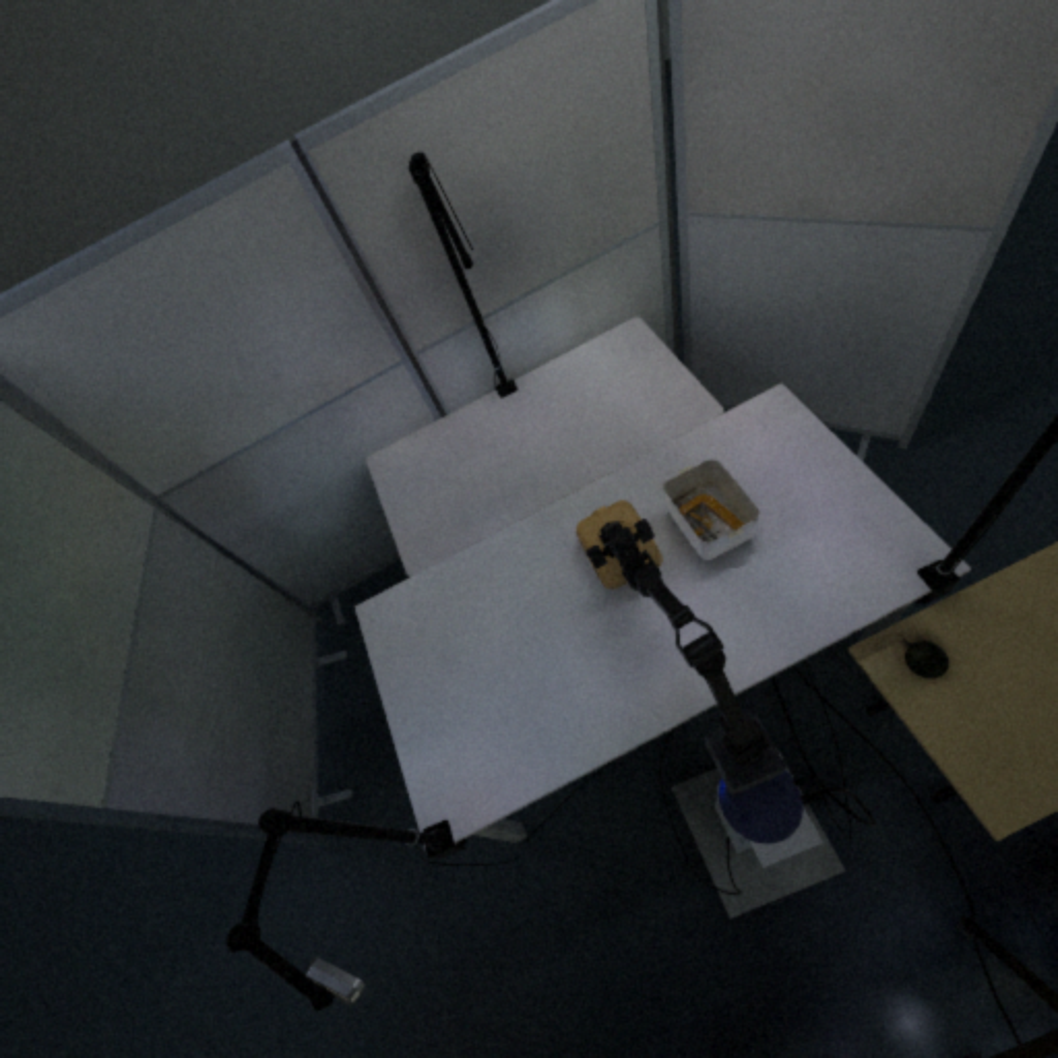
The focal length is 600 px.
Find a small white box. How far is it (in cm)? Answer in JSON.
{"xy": [691, 478], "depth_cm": 180.7}
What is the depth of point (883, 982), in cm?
178.8
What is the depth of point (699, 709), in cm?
156.9
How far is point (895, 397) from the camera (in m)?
2.374
